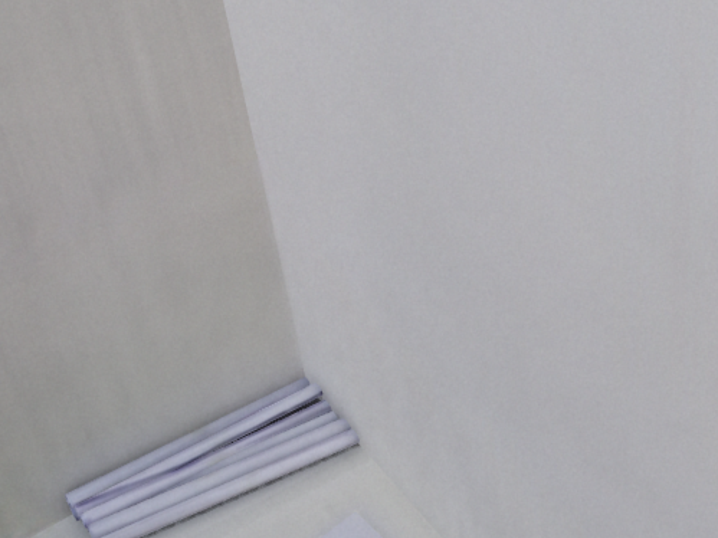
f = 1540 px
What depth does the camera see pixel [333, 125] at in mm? Approximately 908 millimetres
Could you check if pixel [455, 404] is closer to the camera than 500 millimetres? No
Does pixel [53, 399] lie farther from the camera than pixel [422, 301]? Yes
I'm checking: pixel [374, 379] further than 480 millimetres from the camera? Yes
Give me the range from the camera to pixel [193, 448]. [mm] Approximately 1170 millimetres
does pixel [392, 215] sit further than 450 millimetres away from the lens Yes
